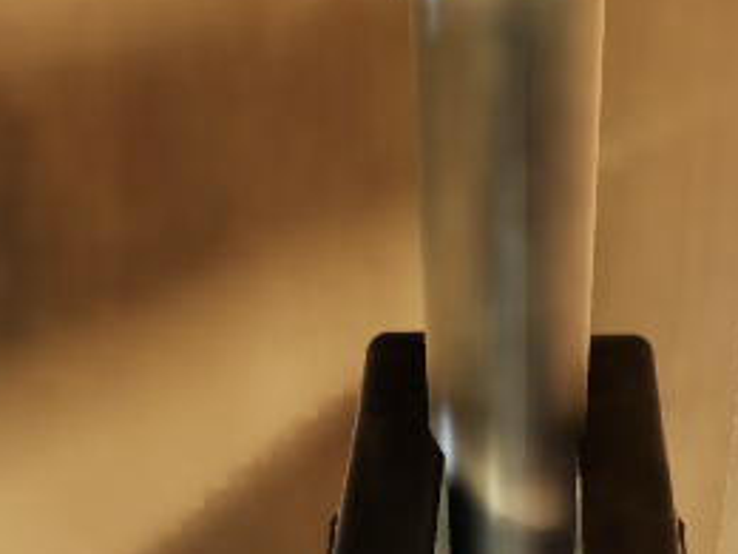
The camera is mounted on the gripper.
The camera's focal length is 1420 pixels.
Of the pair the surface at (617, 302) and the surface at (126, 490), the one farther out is the surface at (617, 302).
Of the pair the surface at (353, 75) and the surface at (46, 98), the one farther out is the surface at (353, 75).
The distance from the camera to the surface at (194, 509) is 121 millimetres.
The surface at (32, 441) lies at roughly 103 millimetres from the camera.
